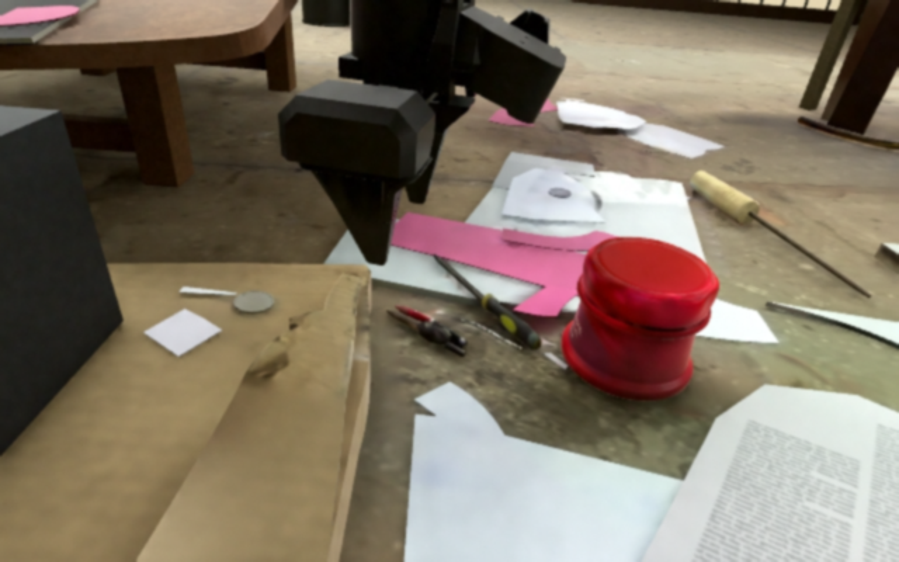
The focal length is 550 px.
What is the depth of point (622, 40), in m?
1.821
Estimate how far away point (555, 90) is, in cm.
112.0
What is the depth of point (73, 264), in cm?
29.1
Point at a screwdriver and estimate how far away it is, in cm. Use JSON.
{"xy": [527, 337], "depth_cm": 39.5}
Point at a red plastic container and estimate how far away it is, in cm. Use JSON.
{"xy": [593, 344], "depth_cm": 36.4}
